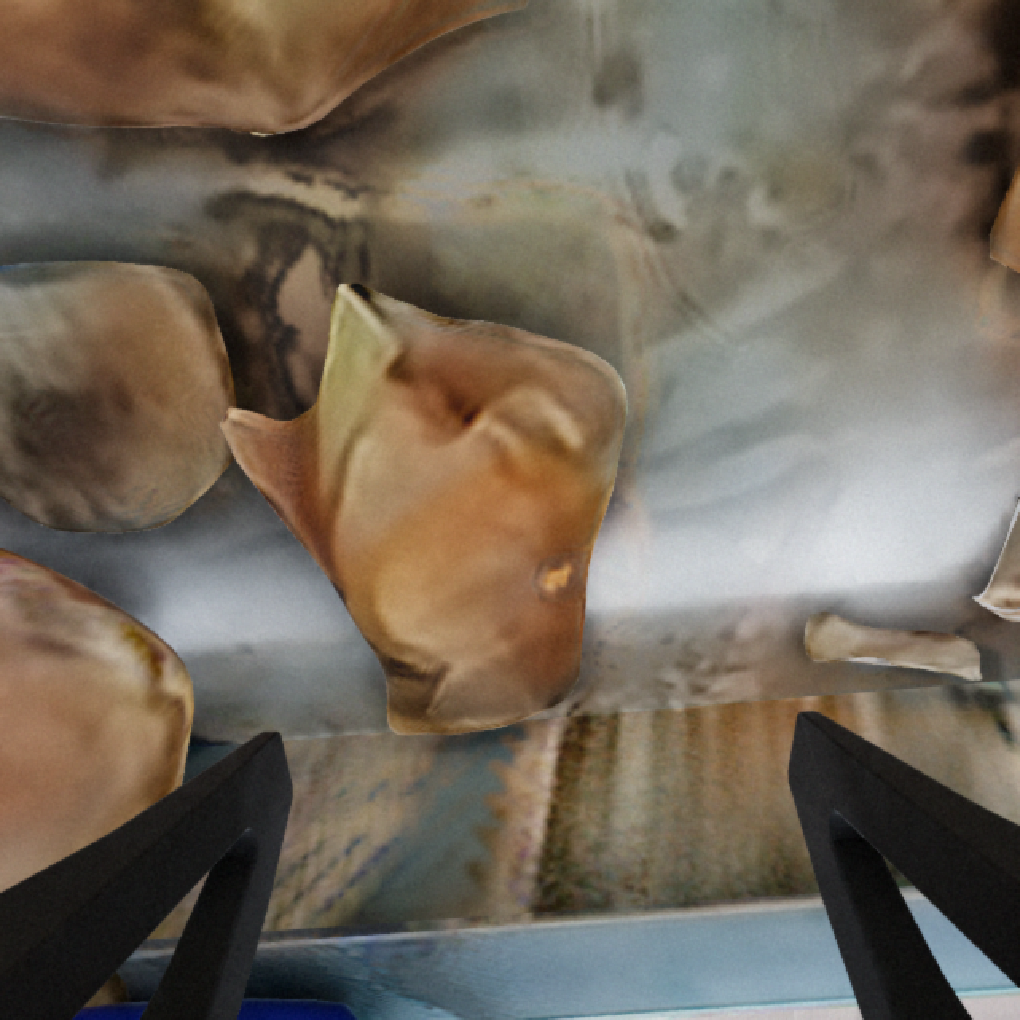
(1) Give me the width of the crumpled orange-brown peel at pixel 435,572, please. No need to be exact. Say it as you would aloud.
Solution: Three inches.
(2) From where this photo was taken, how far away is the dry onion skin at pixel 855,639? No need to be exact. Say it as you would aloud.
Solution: Seven inches.
